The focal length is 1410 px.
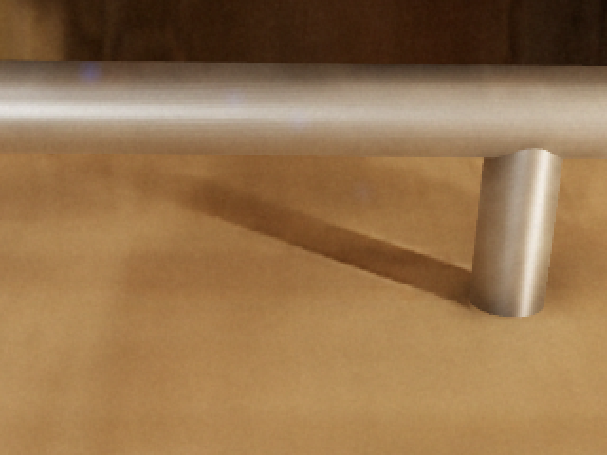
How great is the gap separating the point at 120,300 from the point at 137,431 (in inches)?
1.26

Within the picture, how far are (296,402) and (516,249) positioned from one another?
36 millimetres

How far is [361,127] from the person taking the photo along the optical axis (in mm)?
165

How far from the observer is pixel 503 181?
17.1 centimetres

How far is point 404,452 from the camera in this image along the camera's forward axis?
14.6 centimetres

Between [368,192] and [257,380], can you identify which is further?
[368,192]

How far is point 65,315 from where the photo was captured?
0.565 feet

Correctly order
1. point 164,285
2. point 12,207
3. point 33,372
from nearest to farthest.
1. point 33,372
2. point 164,285
3. point 12,207

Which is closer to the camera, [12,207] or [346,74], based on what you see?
[346,74]

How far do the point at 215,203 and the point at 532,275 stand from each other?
0.054 metres

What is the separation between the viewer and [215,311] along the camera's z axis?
175 mm

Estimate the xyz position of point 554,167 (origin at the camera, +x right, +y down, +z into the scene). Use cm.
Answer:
(3.0, -0.7, 17.1)

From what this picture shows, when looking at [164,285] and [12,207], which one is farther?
[12,207]

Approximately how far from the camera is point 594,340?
0.172 meters

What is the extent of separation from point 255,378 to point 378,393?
0.046 feet

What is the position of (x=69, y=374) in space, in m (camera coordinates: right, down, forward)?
(-0.027, 0.017, 0.158)

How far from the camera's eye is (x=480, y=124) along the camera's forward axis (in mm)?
166

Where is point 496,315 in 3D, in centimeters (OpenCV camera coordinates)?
(2.4, 1.1, 17.7)

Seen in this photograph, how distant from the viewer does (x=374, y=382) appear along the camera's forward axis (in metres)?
0.160

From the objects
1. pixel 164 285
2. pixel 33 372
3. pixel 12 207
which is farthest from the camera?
pixel 12 207

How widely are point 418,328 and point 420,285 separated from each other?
0.013 meters

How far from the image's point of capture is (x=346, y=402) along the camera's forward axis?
0.509 ft
